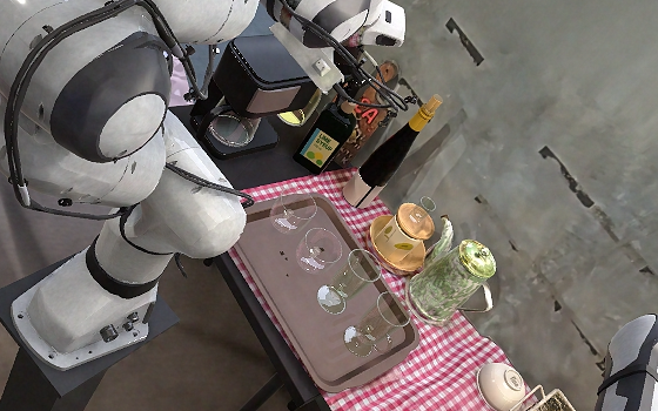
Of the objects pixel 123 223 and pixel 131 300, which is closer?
pixel 123 223

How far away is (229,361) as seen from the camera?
77.51 inches

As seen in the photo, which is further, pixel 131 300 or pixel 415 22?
pixel 415 22

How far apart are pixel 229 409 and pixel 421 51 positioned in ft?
3.735

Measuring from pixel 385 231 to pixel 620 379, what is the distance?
854 millimetres

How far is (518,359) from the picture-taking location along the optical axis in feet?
4.739

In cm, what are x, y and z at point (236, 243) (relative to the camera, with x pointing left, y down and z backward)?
(18.4, 7.6, -129.8)

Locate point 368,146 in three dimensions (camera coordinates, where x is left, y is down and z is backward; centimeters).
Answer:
(-10.0, -15.0, -163.6)

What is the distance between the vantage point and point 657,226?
1174mm

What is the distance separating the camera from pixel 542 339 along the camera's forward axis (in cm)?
139.1

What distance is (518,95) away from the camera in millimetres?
1312

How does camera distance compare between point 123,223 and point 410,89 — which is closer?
point 123,223

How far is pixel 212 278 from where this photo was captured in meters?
2.119

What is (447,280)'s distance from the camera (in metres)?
1.381

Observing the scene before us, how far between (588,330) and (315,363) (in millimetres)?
561

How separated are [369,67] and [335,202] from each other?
1.117ft

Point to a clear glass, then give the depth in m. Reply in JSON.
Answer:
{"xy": [321, 247], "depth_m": 1.389}

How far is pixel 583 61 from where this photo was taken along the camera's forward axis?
1.206 metres

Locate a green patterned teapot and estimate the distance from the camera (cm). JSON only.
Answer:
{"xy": [443, 295], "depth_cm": 139.8}

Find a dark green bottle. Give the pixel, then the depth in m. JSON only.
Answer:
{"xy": [313, 154], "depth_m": 1.523}
